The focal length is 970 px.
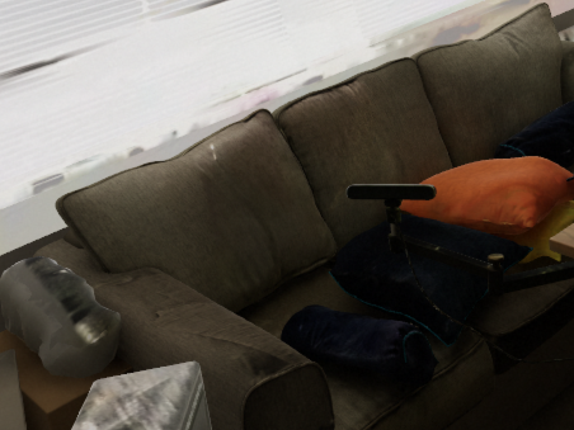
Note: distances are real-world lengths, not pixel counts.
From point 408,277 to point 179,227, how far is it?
599 millimetres

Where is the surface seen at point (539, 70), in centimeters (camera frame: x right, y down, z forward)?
(87.0, -50.1, 337.2)

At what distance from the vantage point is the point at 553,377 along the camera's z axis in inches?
112.02

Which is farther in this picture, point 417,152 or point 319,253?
point 417,152

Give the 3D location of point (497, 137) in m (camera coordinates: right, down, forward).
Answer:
(0.696, -0.257, 3.233)

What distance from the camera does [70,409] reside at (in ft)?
7.150

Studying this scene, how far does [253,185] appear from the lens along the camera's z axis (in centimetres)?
265.3

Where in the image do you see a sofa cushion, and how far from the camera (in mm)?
[230, 217], 2582 mm

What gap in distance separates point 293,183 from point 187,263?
439 millimetres

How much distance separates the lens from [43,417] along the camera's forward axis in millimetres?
2172

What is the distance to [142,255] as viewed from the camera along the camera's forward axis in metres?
2.439

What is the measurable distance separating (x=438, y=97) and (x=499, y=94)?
226 millimetres

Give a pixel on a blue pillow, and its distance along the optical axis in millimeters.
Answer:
(340, 334), 2360 millimeters

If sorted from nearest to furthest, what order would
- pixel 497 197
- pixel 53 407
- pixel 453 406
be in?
pixel 53 407 → pixel 453 406 → pixel 497 197

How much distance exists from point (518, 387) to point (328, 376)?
2.085 feet

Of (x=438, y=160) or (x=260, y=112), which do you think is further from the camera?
(x=438, y=160)

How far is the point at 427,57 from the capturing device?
3181 millimetres

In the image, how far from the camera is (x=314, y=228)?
2.778 metres

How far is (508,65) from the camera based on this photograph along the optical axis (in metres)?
3.295
